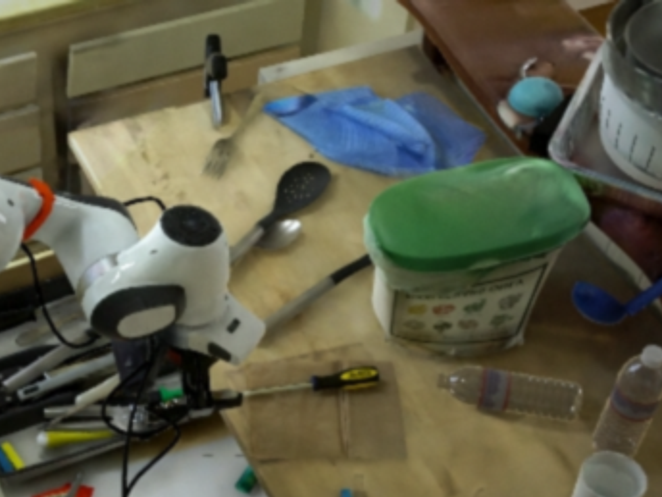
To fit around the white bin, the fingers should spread 0.26 m.
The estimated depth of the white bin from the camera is 1.78 m.
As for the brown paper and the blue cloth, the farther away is the blue cloth.
